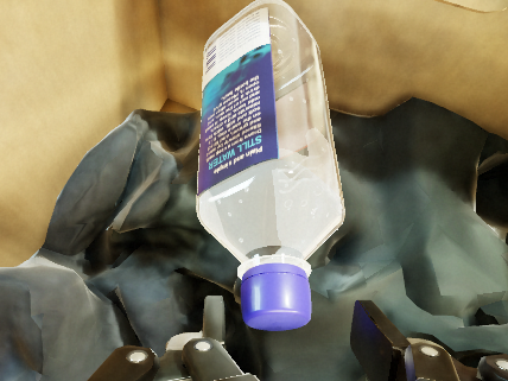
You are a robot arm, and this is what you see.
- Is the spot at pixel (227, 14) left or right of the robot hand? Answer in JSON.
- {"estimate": "left"}
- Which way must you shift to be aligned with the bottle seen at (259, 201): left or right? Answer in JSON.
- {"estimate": "left"}
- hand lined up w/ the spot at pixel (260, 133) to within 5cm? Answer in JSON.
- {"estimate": false}
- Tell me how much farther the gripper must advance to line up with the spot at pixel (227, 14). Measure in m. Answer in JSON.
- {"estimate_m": 0.147}
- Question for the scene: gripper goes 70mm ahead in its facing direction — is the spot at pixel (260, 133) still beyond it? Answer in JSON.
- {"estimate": false}
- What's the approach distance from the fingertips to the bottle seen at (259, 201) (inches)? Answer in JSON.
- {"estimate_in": 0.6}
